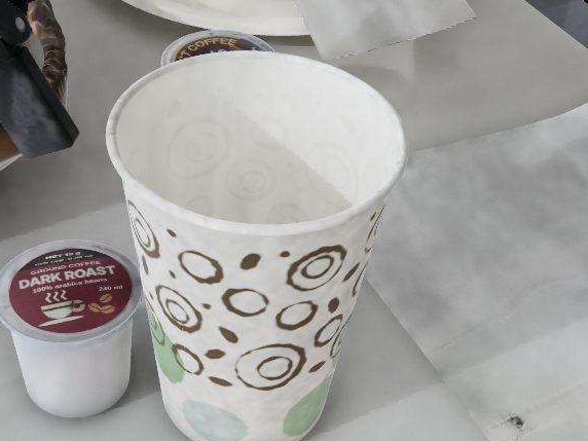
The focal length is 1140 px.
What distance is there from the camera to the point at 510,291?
1.482 feet

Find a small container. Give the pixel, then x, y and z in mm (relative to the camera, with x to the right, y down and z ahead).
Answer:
(46, 297), at (-81, 25, 371)

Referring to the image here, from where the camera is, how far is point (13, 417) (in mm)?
390

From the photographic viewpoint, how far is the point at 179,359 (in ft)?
1.175

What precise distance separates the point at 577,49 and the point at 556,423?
258 mm

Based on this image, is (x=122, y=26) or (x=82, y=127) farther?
(x=122, y=26)

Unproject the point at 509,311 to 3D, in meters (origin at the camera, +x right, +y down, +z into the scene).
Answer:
(0.083, 0.035, 0.443)

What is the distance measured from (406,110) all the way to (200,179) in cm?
18.6

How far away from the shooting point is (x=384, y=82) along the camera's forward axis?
0.563 metres

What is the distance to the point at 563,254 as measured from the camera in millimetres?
470

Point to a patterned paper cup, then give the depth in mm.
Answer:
(210,193), 390 mm

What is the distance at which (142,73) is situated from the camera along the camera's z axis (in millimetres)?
557

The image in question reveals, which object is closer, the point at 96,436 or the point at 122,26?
the point at 96,436

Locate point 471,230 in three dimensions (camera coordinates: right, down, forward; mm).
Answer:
(74, 4, 476)

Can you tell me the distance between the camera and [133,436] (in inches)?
15.27

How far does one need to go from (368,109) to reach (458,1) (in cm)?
21.3

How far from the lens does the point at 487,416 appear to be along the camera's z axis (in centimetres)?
40.2

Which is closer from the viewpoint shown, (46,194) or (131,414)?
(131,414)

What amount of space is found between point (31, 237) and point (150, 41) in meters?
0.158
